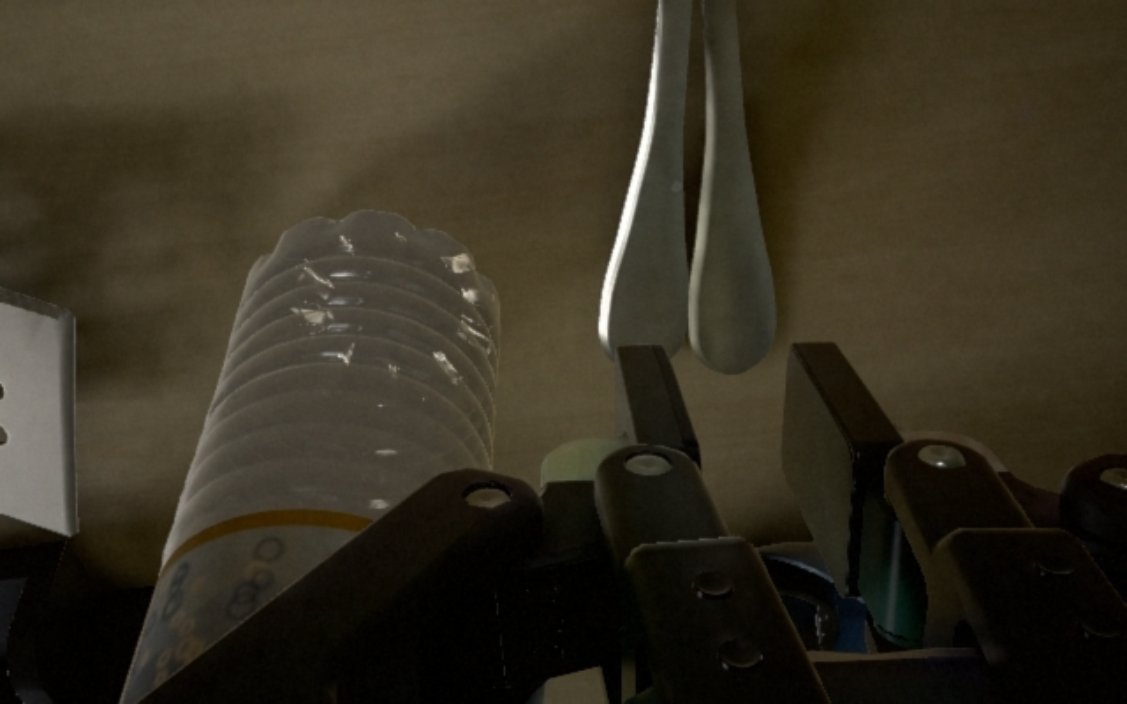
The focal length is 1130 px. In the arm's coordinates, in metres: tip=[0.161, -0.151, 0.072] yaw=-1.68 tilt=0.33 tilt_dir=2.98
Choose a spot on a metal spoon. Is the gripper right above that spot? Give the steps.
Metal spoon: at (629, 298)
Where the gripper would land: (668, 105)
Offset right in the image ≈ -0.005 m
Offset up in the image ≈ -0.061 m
Image right, in the arm's axes = (cos(yaw), sin(yaw)) = (cos(-1.68), sin(-1.68)) = (-0.109, -0.994)
Image up, in the arm's axes = (-sin(yaw), cos(yaw)) = (0.994, -0.109)
Move = offset right · image right + offset up · image up = -0.005 · (-0.109, -0.994) + (-0.061) · (0.994, -0.109) = (-0.060, 0.012) m
New position = tip + move = (0.161, -0.151) + (-0.060, 0.012) = (0.101, -0.139) m
Length of the move = √((-0.060)² + 0.012²) = 0.061 m
Lined up (within 0.02 m)? 0.061 ≥ 0.02, so no
